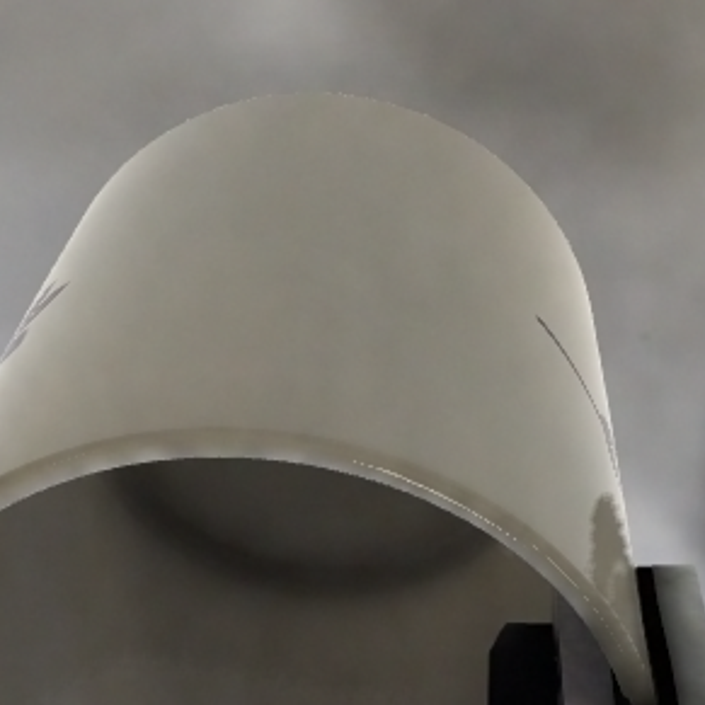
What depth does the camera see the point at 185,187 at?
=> Approximately 7.2 inches
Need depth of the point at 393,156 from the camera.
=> Approximately 7.5 inches
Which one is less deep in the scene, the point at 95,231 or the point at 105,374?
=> The point at 105,374
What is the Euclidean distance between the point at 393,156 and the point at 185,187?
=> Approximately 1.1 inches
